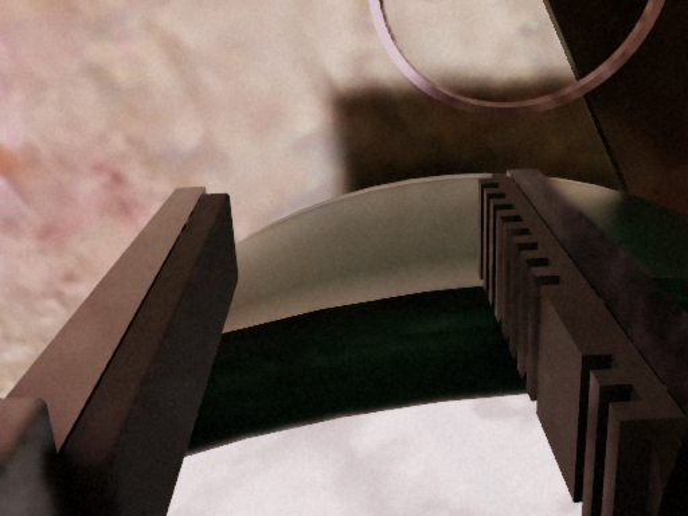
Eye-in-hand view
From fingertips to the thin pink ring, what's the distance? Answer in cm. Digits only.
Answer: 17.3
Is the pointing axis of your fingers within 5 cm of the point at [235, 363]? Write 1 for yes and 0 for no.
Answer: 1
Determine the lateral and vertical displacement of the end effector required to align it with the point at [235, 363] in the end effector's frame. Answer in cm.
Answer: 1.9 to the left and 2.9 down
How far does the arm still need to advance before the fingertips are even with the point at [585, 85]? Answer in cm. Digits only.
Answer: 15.4
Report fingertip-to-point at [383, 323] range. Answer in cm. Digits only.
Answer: 3.0
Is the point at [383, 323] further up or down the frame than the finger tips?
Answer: down
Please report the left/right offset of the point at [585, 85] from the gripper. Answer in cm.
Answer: 7.2 to the right
